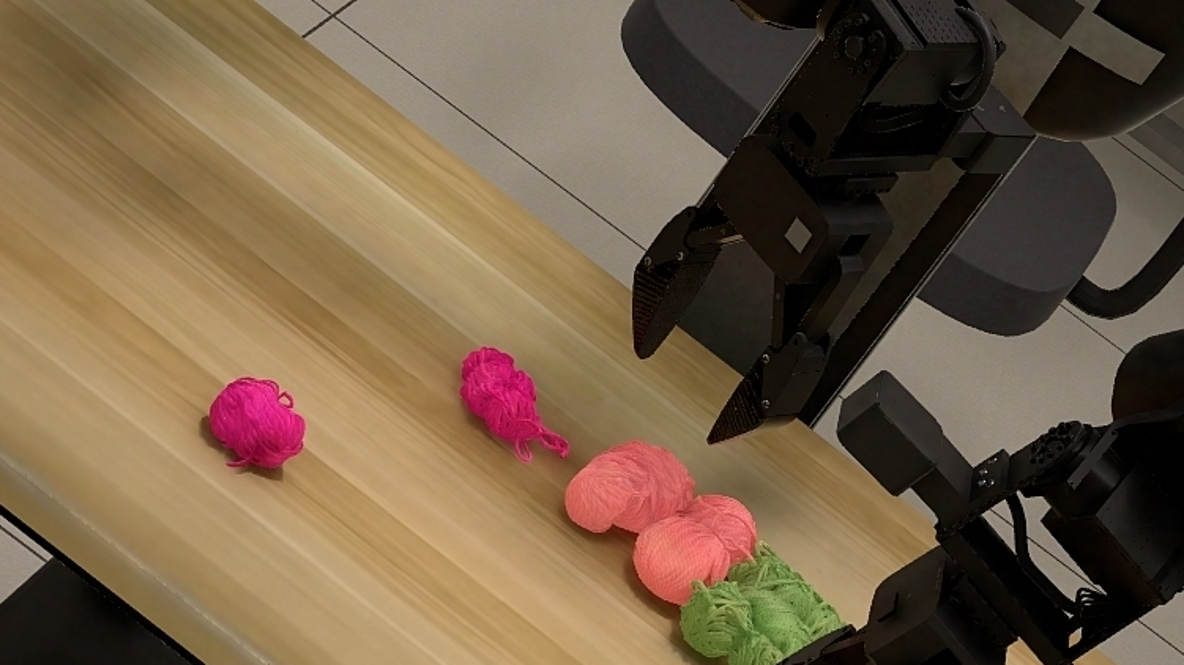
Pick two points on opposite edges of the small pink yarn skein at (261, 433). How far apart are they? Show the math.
Real size ≈ 5.0 cm
Endpoints: (239, 378), (275, 467)
Apparent size = √((275 − 239)² + (467 − 378)²) = 96 px
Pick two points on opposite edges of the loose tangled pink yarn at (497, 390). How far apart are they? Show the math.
Real size ≈ 6.8 cm
Endpoints: (468, 357), (545, 447)
Apparent size = √((545 − 468)² + (447 − 357)²) = 118 px
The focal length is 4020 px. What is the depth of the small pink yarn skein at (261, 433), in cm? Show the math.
Distance from the camera = focal length × real size / apparent size = 4020 × 5.0 / 96 = 209.4 cm
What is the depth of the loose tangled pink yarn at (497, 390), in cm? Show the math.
Distance from the camera = focal length × real size / apparent size = 4020 × 6.8 / 118 = 231.7 cm
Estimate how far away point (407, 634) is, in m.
2.062
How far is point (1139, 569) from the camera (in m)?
1.973
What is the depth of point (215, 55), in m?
2.428
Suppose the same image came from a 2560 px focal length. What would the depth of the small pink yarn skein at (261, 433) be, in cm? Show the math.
Distance from the camera = focal length × real size / apparent size = 2560 × 5.0 / 96 = 133.3 cm
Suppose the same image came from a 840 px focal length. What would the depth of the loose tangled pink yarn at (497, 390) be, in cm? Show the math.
Distance from the camera = focal length × real size / apparent size = 840 × 6.8 / 118 = 48.4 cm
